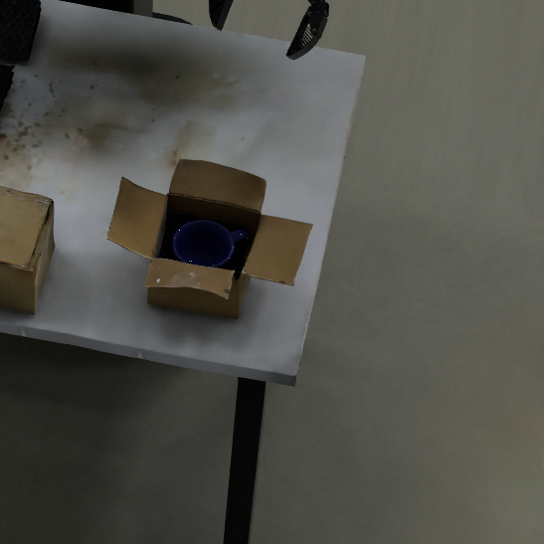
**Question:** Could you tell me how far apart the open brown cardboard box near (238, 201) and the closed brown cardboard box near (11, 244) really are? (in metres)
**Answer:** about 0.31 m

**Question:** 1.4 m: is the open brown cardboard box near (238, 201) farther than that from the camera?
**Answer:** yes

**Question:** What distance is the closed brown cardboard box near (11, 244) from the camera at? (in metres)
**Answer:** about 2.53 m

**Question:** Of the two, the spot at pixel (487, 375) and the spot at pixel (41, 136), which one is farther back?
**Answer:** the spot at pixel (487, 375)

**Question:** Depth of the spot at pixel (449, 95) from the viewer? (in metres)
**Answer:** about 3.85 m

